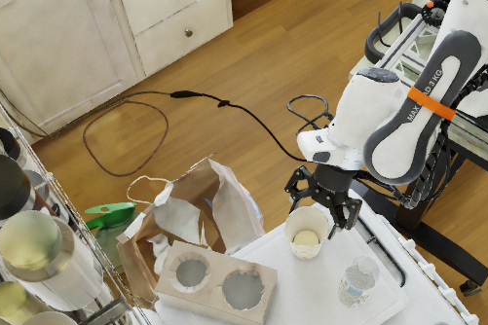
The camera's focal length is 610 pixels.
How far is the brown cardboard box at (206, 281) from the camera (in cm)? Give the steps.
Physical size: about 22.8 cm
Edges: (162, 269), (272, 301)
Size in pixels = sqrt((272 - 162)^2 + (301 - 269)^2) = 115 px
Depth = focal length * physical size / size in pixels = 610 * 22.8 / 115 = 120.9 cm
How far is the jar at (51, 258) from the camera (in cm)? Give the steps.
Physical size: about 5.3 cm
Edges: (24, 285), (76, 234)
Size in pixels = sqrt((76 - 24)^2 + (285 - 234)^2) = 73 px
Depth = focal length * physical size / size in pixels = 610 * 5.3 / 73 = 44.3 cm
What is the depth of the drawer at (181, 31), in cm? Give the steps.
Physical size: about 43.1 cm
Edges: (139, 56), (225, 7)
Size in pixels = sqrt((225 - 139)^2 + (56 - 7)^2) = 99 px
Depth = focal length * physical size / size in pixels = 610 * 43.1 / 99 = 265.6 cm
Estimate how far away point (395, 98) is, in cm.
101.8
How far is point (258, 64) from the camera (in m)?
2.673
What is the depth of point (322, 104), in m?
2.585
